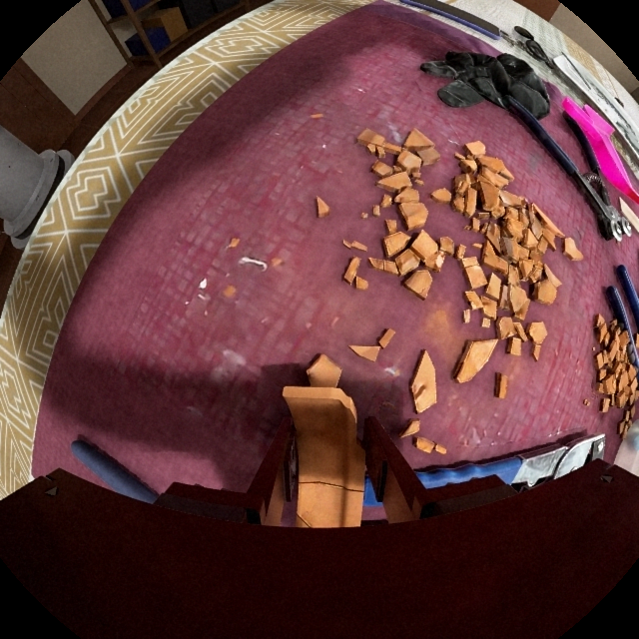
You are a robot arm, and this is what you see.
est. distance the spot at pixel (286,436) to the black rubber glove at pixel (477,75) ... 34.6 cm.
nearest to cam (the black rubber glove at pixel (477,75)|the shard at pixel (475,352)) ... The shard.
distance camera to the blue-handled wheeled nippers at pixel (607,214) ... 14.5 cm.
